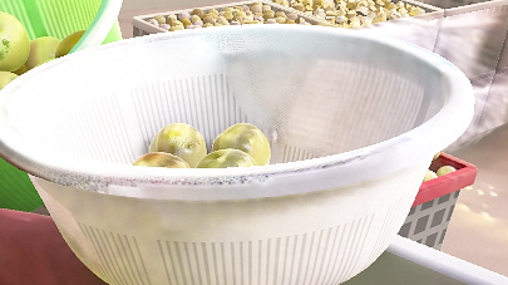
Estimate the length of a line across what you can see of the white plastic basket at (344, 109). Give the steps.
Real size ≈ 16.9 cm
Opposite edges: (29, 176), (432, 157)
Size in pixels = √((432 - 29)² + (176 - 157)²) = 403 px
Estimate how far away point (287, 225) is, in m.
0.306
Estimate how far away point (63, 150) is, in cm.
43.7
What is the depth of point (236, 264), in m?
0.320
